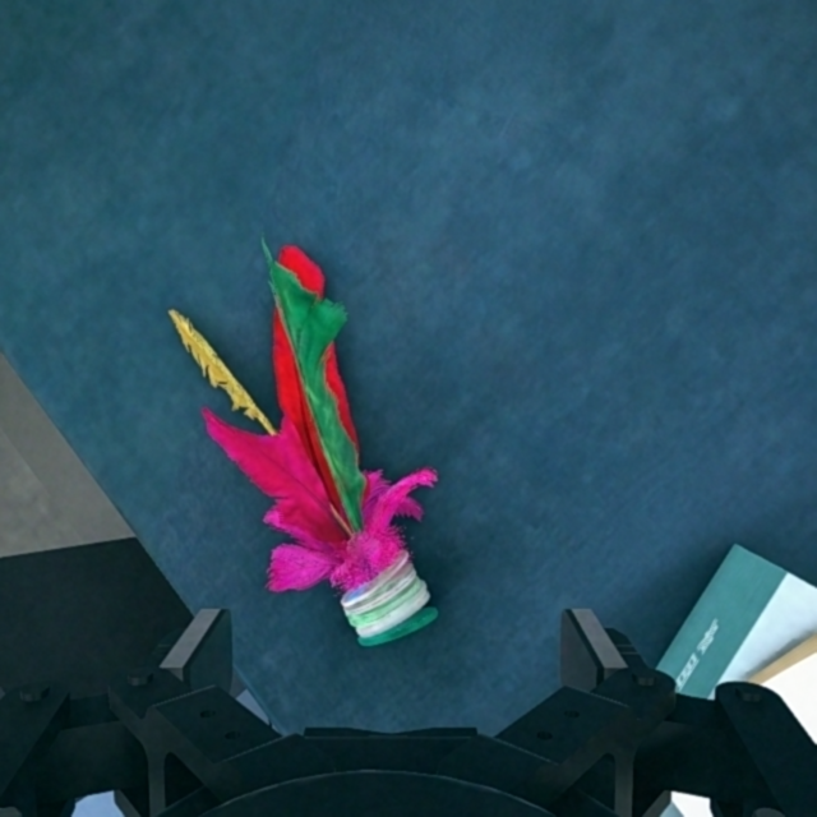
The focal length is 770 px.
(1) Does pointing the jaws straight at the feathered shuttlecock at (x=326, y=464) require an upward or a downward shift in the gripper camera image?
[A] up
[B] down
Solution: [A]
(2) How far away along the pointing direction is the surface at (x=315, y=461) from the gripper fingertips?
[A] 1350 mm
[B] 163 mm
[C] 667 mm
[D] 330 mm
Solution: [B]
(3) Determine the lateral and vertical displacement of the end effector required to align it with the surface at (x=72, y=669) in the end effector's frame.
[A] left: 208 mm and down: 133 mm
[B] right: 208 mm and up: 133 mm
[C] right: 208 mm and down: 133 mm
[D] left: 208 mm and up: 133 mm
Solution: [A]
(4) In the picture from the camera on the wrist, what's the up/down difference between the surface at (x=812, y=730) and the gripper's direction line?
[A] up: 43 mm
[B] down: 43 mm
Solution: [B]
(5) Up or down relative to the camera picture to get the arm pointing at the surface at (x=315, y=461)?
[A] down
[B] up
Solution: [B]
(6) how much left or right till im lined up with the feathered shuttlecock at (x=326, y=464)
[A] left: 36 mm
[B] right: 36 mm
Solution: [A]
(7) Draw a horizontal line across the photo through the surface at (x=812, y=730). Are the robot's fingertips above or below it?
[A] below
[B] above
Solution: [B]
